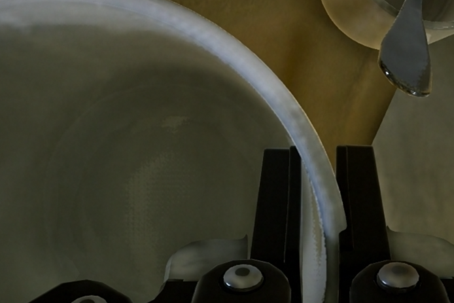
> L/R offset to the silver utensil located at (x=398, y=51) from the tips? Report lengths in centimetres.
right by 2.8 centimeters
> How far must the jaws travel forward to reach the level of the silver utensil located at (x=398, y=51)? Report lengths in centimetres.
about 12.0 centimeters
